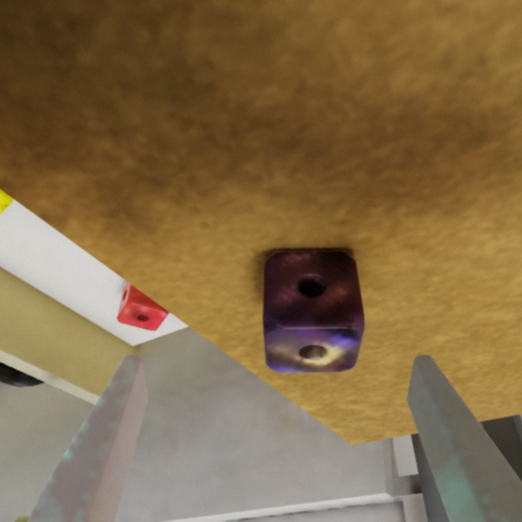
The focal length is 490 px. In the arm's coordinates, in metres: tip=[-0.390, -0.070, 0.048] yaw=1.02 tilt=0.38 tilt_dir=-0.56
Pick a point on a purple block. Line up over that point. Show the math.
Purple block: pixel (303, 286)
Where the gripper would land: (274, 231)
Offset right in the image ~ 0.011 m
Offset up in the image ~ -0.016 m
Image right, in the arm's axes = (cos(yaw), sin(yaw)) = (cos(1.02), sin(1.02)) = (0.523, 0.852)
Image up, in the arm's axes = (-sin(yaw), cos(yaw)) = (-0.852, 0.523)
Move = offset right * image right + offset up * image up = 0.011 * (0.523, 0.852) + (-0.016) * (-0.852, 0.523) = (0.019, 0.001) m
Target = tip + move = (-0.390, -0.070) + (0.019, 0.001) = (-0.371, -0.069) m
Distance to move = sqrt(0.019**2 + 0.001**2) = 0.019 m
Lined up before the move (within 0.02 m)? 0.019 < 0.02, so yes
